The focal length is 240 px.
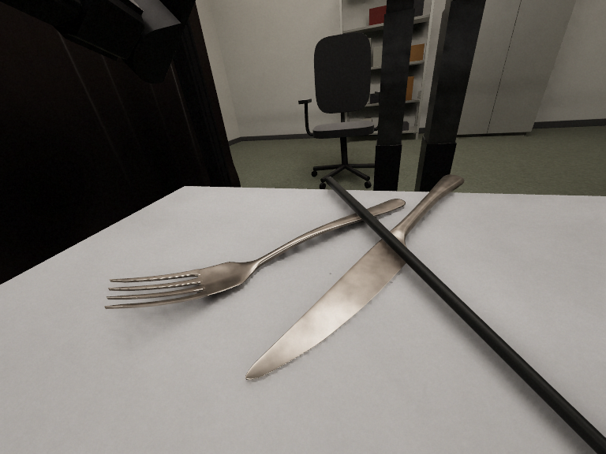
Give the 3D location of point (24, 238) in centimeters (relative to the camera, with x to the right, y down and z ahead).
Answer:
(-99.4, 4.1, 84.6)

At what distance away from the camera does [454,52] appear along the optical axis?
1.244ft

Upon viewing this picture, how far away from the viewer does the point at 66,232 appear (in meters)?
0.951

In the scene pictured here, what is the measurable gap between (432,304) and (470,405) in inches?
1.57

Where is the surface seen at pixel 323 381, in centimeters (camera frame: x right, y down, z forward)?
(0.7, 5.5, 8.5)

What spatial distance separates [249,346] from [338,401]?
41mm

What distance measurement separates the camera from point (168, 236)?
189 millimetres

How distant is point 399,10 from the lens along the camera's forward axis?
0.376 m

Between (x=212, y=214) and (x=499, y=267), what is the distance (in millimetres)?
208

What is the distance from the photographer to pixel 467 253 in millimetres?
135

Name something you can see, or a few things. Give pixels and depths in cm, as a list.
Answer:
- silver fork [222, 273]: 13.7 cm
- black chopstick [565, 407]: 6.5 cm
- silver knife [289, 348]: 9.5 cm

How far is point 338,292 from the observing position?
0.116 metres

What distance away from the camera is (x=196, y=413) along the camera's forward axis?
0.081 m

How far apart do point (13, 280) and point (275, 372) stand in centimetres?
19.6

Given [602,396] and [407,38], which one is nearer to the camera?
[602,396]

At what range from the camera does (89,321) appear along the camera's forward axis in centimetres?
12.1

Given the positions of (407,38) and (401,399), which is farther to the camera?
(407,38)

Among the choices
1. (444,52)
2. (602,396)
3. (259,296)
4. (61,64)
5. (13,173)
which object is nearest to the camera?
(602,396)
